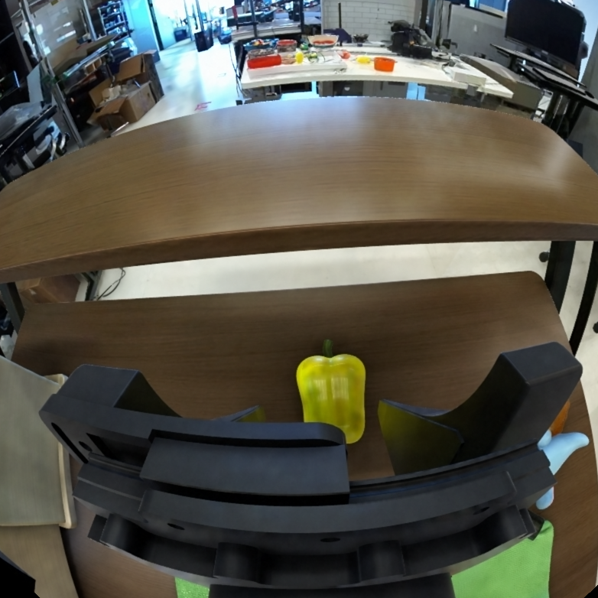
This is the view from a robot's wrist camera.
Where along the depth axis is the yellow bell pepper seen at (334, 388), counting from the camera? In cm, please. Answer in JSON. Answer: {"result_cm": 16.4}
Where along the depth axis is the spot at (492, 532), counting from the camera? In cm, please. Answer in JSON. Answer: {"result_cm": 2.6}
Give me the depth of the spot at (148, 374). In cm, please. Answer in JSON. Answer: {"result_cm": 21.8}
